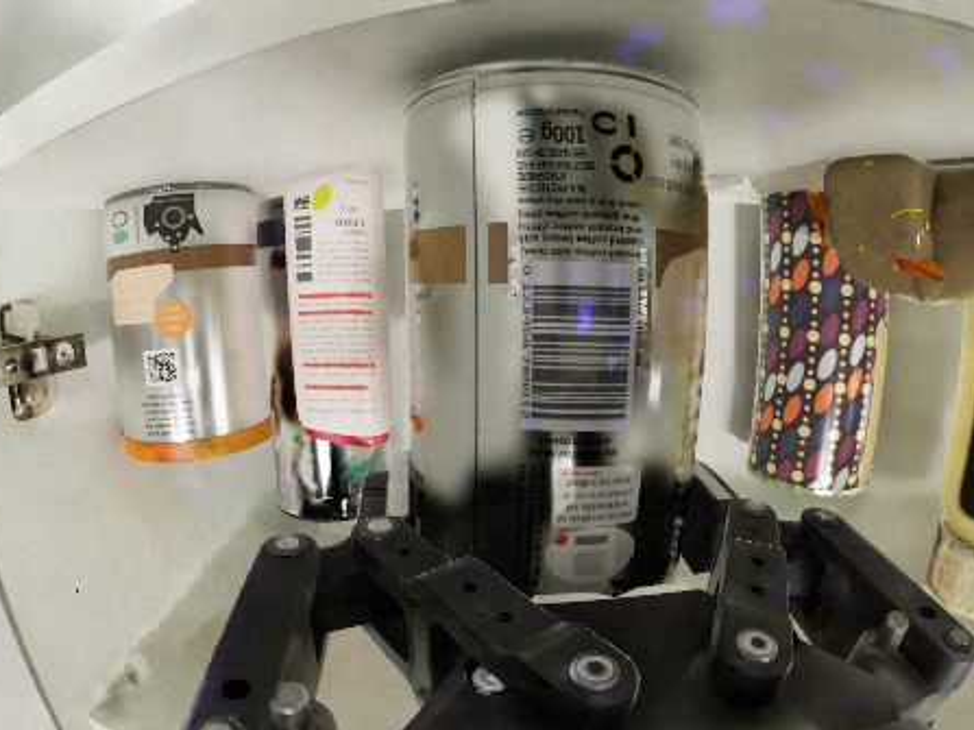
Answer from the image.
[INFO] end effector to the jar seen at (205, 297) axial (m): 0.07
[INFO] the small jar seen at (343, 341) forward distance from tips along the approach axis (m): 0.08
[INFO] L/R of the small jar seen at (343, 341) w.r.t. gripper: left
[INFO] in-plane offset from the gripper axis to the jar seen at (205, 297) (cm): 12 to the left / 4 up
